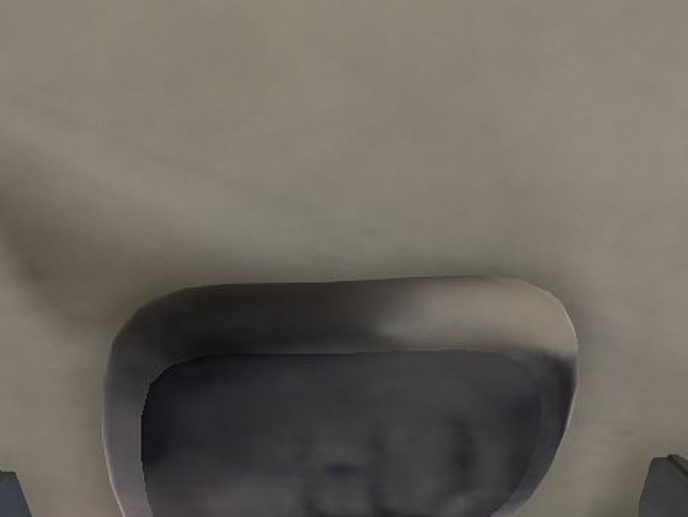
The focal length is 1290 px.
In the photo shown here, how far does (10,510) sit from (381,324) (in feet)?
0.153

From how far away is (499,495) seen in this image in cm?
15.9

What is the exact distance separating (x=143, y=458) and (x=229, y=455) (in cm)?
1.0

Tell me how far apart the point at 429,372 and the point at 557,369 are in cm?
1.5

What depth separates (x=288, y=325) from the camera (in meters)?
0.145

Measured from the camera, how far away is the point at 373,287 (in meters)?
0.148

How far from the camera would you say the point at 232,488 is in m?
0.158

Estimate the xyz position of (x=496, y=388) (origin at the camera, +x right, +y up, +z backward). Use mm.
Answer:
(17, -15, -148)

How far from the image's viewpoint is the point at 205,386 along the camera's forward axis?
14.8 centimetres

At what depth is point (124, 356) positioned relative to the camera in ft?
0.486

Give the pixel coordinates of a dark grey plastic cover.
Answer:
(297, 476)

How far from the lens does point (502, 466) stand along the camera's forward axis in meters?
0.156

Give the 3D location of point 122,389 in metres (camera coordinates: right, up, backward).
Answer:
(-0.026, -0.015, -0.150)

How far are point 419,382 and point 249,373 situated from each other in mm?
19

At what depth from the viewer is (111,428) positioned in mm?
154
